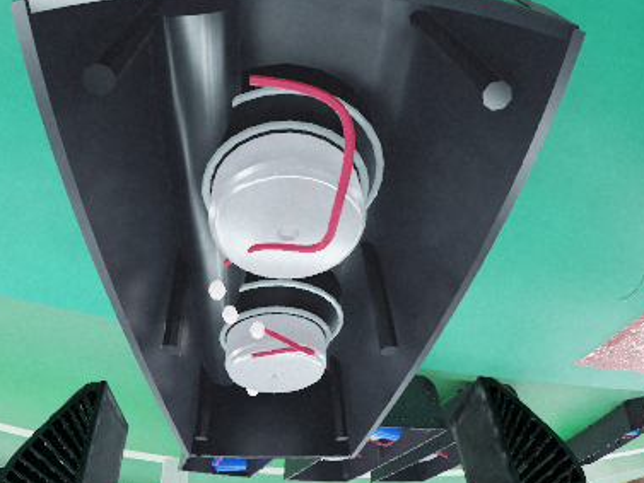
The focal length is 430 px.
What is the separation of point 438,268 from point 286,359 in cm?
7.4

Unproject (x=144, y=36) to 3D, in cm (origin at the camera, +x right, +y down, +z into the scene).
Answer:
(-3.6, -4.5, 8.0)

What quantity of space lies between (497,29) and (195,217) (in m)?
0.10

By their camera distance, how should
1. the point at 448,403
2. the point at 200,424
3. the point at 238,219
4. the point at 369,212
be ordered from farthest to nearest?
the point at 448,403 > the point at 200,424 > the point at 369,212 > the point at 238,219

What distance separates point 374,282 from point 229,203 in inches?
2.78

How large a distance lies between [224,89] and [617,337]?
19.22 inches

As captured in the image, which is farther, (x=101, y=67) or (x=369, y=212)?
(x=369, y=212)

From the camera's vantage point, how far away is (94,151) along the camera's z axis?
79 millimetres

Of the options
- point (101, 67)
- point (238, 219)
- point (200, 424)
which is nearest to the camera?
point (101, 67)

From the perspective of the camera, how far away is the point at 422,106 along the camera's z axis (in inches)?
4.75

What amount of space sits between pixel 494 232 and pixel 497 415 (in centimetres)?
5.3

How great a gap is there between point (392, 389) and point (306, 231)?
0.256ft

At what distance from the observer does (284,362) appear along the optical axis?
0.16m

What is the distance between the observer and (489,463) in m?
0.10

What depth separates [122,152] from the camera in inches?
3.73

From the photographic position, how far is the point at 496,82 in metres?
0.07

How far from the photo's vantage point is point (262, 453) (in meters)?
0.20

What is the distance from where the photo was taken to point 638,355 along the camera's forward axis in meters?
0.45

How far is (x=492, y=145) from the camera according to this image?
89mm

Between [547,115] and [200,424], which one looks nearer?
[547,115]

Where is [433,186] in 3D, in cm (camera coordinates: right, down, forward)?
(3.2, -1.6, 12.0)

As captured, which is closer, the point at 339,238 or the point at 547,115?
the point at 547,115

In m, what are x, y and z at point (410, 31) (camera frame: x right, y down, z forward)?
(0.027, -0.060, 0.111)
